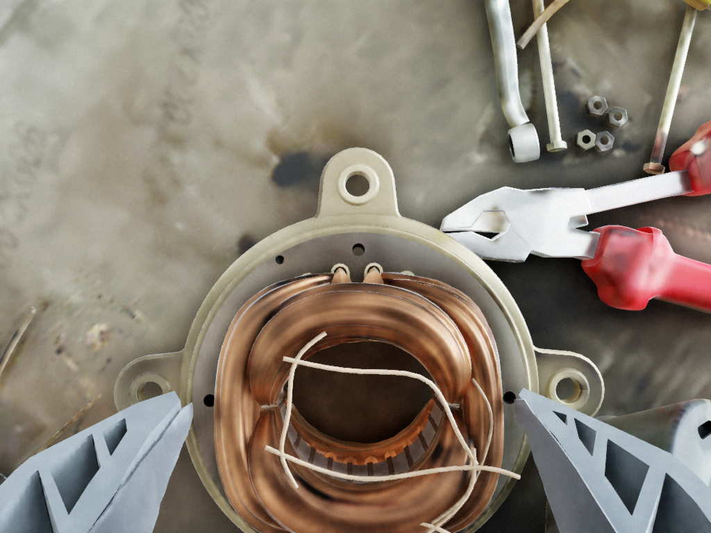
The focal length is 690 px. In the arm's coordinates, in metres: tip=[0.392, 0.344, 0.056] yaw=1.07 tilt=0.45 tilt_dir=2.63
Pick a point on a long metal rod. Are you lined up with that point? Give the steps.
Long metal rod: at (677, 71)
Where the gripper would land: (352, 373)
Error right in the image ≈ 0.109 m
Error up in the image ≈ 0.101 m
Image right, in the arm's axes = (cos(yaw), sin(yaw)) = (cos(1.07), sin(1.07)) = (0.480, 0.877)
Image up, in the arm's axes = (-sin(yaw), cos(yaw)) = (-0.877, 0.480)
Move = error right × image right + error up × image up = 0.109 × (0.480, 0.877) + 0.101 × (-0.877, 0.480) = (-0.036, 0.144) m
New position = tip + move = (0.392, 0.344) + (-0.036, 0.144) = (0.356, 0.488) m
Length of the move = √((-0.036)² + 0.144²) = 0.148 m
Lined up (within 0.02 m)? 0.148 ≥ 0.02, so no
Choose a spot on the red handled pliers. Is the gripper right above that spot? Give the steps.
Red handled pliers: at (653, 261)
Where the gripper would land: (352, 373)
Error right in the image ≈ 0.093 m
Error up in the image ≈ 0.037 m
Image right, in the arm's axes = (cos(yaw), sin(yaw)) = (cos(1.07), sin(1.07)) = (0.480, 0.877)
Image up, in the arm's axes = (-sin(yaw), cos(yaw)) = (-0.877, 0.480)
Move = error right × image right + error up × image up = 0.093 × (0.480, 0.877) + 0.037 × (-0.877, 0.480) = (0.012, 0.099) m
New position = tip + move = (0.392, 0.344) + (0.012, 0.099) = (0.404, 0.443) m
Length of the move = √(0.012² + 0.099²) = 0.100 m
Lined up (within 0.02 m)? 0.100 ≥ 0.02, so no
